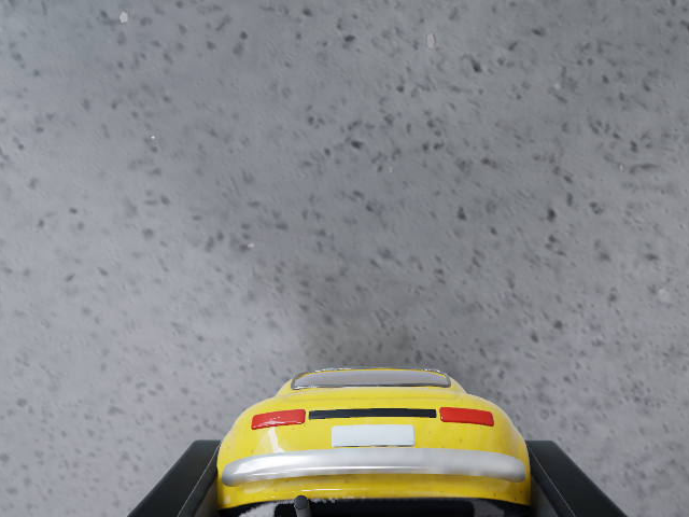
Between the surface at (514, 463) and the surface at (419, 112), what's closest to the camera? Closer: the surface at (514, 463)
The surface at (303, 479) vs the surface at (619, 208), which is nearer the lens? The surface at (303, 479), I think.
How far is the surface at (130, 14) to the surface at (303, 479)? Approximately 141 mm.
Please compute the straight-line distance between the surface at (419, 112) and the surface at (407, 315). Straight line: 53 mm.
How far into the scene is the surface at (628, 212), counting from the camera? About 183 mm.
please estimate depth for the surface at (407, 315) 183 mm from the camera.
Checking: how far is the surface at (130, 14) from my camera right now? Maybe 185 mm.
